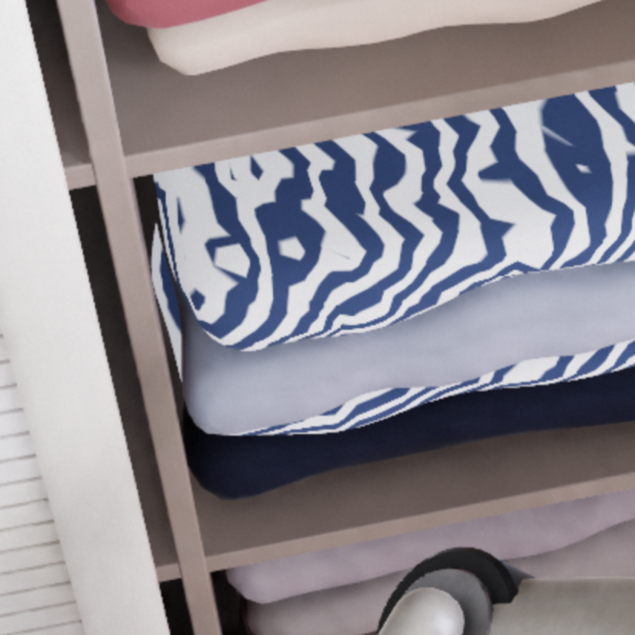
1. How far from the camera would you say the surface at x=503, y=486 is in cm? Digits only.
215
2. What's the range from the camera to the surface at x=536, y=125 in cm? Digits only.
201
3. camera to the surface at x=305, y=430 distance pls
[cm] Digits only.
208
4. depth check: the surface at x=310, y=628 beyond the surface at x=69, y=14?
yep
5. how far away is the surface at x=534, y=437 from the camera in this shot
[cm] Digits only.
217
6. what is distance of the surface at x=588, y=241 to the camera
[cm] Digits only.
197
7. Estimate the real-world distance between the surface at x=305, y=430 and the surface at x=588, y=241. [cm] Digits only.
23
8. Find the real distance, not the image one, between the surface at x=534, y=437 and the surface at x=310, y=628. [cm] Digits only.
23
